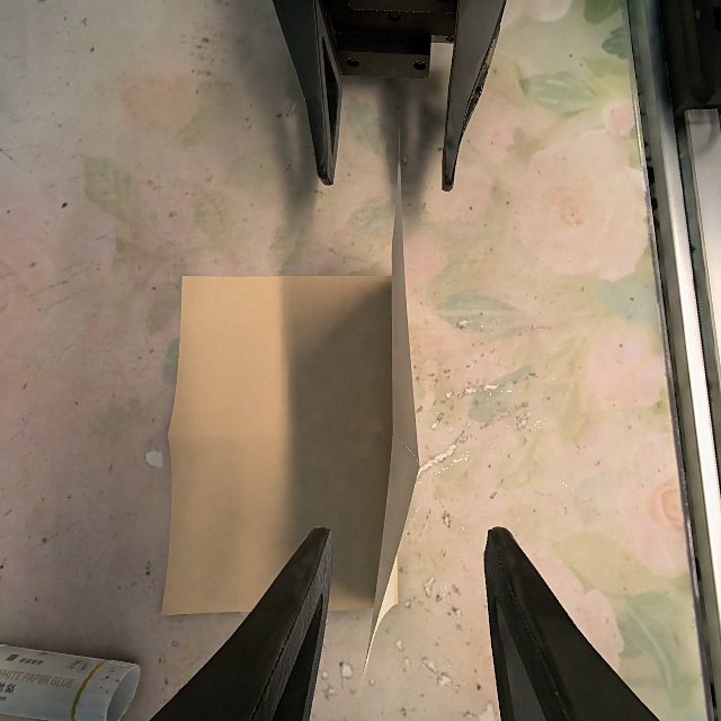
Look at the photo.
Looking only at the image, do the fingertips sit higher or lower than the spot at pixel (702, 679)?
higher
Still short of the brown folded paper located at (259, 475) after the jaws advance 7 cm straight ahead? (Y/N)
Y
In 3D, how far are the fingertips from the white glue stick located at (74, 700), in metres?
0.221 m
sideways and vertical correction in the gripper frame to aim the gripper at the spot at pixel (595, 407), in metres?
0.108 m to the right, then 0.048 m down
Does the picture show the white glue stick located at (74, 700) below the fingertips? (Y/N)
Y
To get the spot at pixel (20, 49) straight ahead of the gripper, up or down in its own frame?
up
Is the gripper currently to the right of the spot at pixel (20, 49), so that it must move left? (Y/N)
Y
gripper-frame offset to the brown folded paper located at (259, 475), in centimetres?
8.6 cm to the left, then 7.4 cm down, then 9.8 cm forward
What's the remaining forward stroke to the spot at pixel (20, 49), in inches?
9.8 in
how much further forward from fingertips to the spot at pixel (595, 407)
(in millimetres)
127 mm
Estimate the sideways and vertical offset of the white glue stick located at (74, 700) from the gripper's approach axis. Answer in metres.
0.163 m to the left, then 0.147 m down
